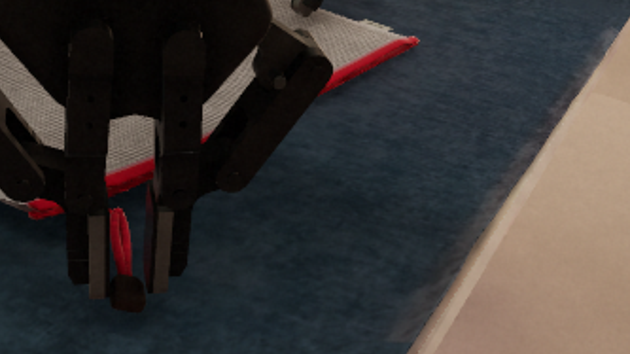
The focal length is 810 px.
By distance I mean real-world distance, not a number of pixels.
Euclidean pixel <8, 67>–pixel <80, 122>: 9.1 inches
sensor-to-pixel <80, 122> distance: 10.1 inches
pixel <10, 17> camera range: 9.5 inches
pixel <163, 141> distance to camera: 10.5 inches
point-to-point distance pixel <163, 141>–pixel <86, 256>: 2.2 inches
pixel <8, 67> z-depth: 18.2 inches
